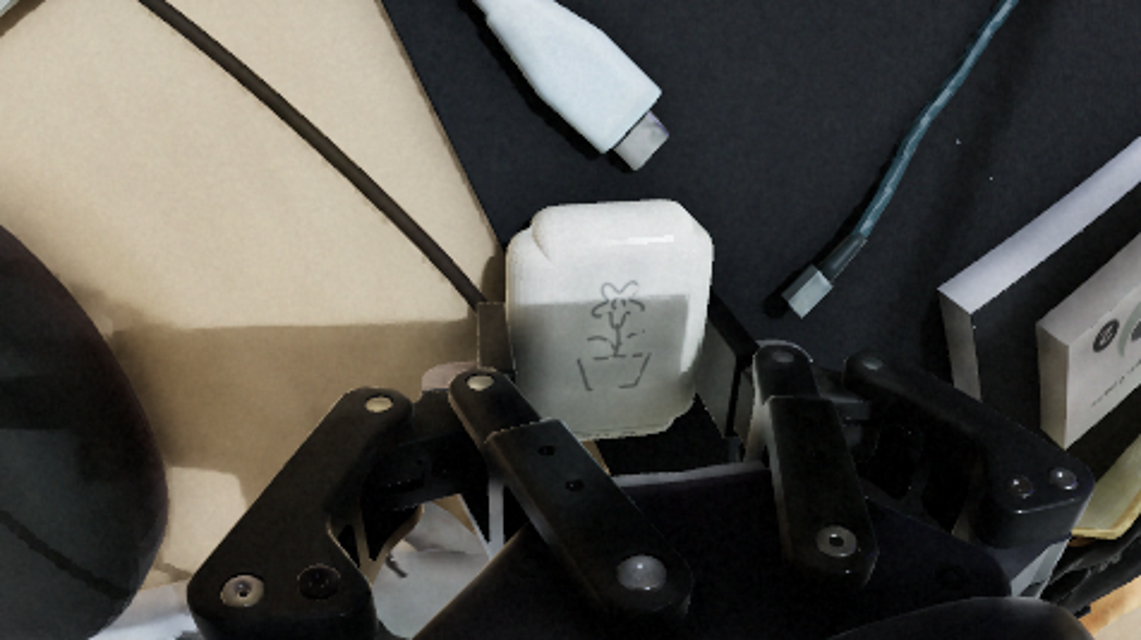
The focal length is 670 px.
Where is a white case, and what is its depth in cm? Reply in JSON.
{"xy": [638, 324], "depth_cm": 14.3}
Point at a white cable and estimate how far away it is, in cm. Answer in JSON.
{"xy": [566, 41], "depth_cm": 13.8}
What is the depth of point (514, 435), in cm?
9.7
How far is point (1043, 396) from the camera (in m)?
0.158
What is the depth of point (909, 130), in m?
0.149
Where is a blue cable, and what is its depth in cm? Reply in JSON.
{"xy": [806, 288], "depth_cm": 15.4}
